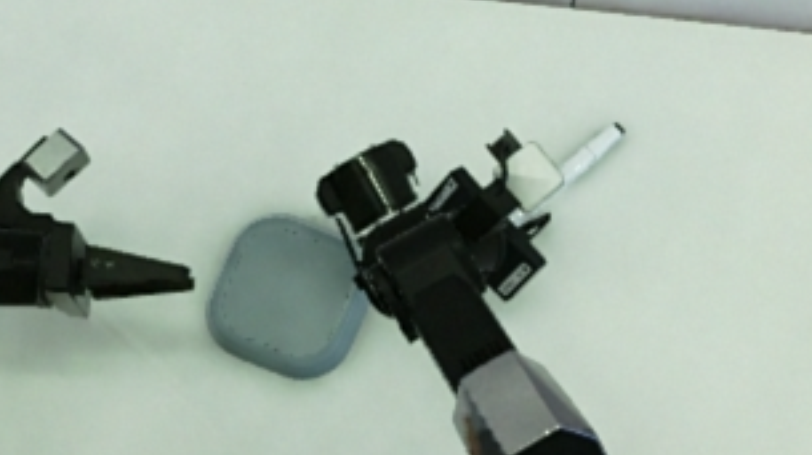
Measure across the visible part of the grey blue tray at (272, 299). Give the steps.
Real size ≈ 13.0 cm
Edges: (261, 367), (319, 223)
Apparent size = sqrt((319 - 261)^2 + (367 - 223)^2) = 155 px
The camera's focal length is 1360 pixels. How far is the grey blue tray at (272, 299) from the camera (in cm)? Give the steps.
Depth = focal length * real size / apparent size = 1360 * 13.0 / 155 = 114.1 cm
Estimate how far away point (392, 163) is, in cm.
100.3
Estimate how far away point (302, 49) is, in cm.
121.3
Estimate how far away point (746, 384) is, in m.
1.14
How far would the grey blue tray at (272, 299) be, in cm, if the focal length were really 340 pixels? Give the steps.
Depth = focal length * real size / apparent size = 340 * 13.0 / 155 = 28.5 cm
